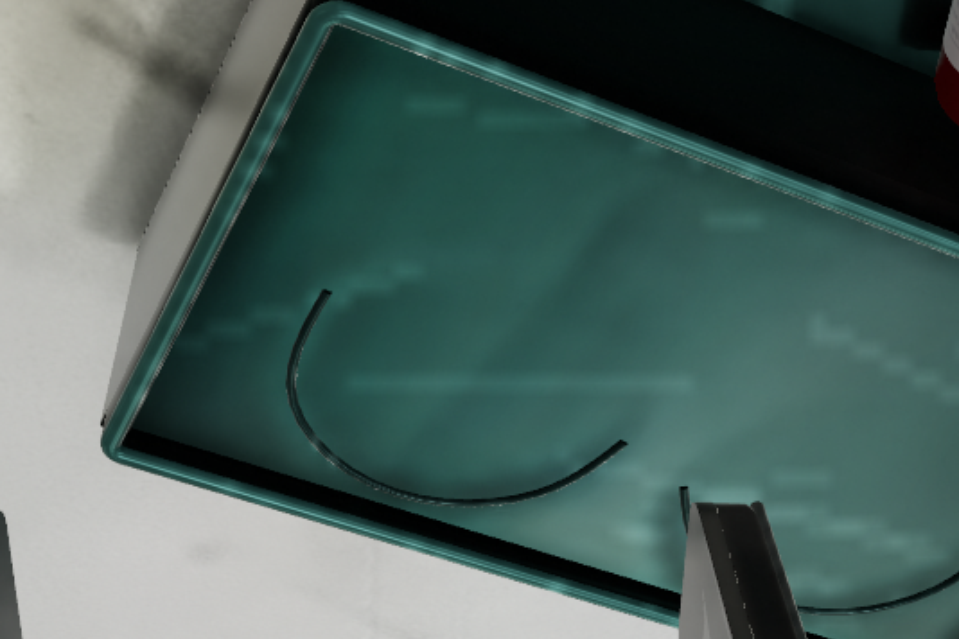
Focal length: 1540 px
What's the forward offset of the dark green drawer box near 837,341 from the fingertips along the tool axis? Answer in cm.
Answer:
16.2 centimetres
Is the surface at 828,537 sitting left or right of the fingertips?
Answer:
Right
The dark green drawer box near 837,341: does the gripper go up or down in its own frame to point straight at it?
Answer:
Down
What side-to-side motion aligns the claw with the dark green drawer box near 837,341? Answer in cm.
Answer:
Right: 10.5 centimetres
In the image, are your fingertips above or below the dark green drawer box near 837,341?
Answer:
Below
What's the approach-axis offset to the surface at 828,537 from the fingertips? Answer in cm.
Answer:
17.5 centimetres
